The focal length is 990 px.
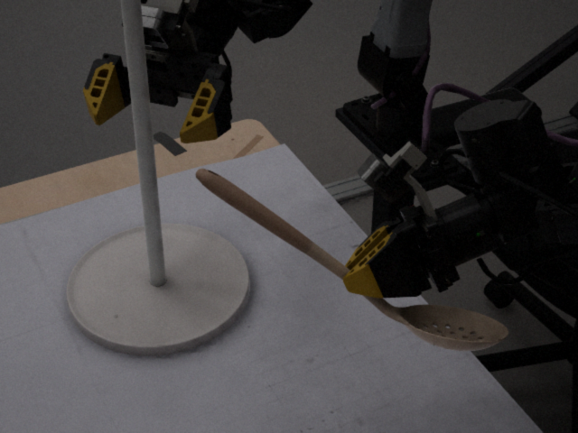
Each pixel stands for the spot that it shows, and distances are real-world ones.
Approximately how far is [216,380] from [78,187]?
16.51 inches

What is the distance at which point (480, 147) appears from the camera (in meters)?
0.873

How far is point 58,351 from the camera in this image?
107.5 centimetres

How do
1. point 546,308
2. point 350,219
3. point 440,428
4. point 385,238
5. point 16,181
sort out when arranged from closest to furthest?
1. point 385,238
2. point 440,428
3. point 350,219
4. point 546,308
5. point 16,181

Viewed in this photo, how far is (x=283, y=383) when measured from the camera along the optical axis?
3.402 ft

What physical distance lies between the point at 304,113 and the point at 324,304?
160.8cm

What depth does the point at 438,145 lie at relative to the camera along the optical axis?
132.4 cm

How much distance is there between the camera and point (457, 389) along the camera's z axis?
3.378 ft

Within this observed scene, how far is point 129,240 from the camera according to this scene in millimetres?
1201

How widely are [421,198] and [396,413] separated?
243 millimetres

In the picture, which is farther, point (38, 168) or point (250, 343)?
point (38, 168)

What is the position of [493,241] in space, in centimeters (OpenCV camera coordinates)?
(18.8, 2.3, 90.6)

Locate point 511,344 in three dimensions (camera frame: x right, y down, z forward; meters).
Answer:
(0.458, 0.263, 2.029)

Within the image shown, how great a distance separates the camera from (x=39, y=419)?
100.3 cm

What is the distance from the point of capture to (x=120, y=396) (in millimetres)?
1025

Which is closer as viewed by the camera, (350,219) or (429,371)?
(429,371)

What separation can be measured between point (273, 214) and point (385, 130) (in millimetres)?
444

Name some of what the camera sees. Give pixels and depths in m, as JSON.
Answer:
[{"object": "white utensil stand", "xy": [197, 269], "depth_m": 1.158}, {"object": "slotted skimmer spoon", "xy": [483, 326], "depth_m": 0.974}]
